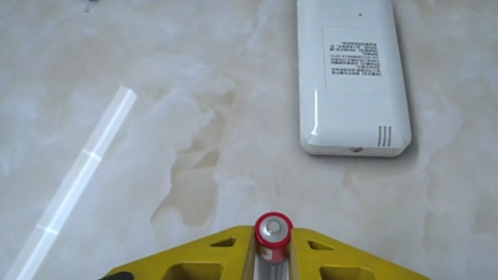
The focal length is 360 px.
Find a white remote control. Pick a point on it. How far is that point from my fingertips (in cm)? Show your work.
Where the fingertips would meet: pixel (272, 244), depth ≈ 9.6 cm
White remote control: pixel (331, 10), depth ≈ 19.6 cm
Forward = object depth - fingertip depth = 19.6 - 9.6 = 10.0 cm
Right of the fingertips ≈ 3.2 cm
Down from the fingertips ≈ -10.3 cm
Straight-line distance = √(forward² + right² + down²) = √(10.0² + 3.2² + (-10.3)²) = 14.7 cm
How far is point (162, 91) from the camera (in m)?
0.194
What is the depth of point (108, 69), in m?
0.197
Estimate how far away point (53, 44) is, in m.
0.200
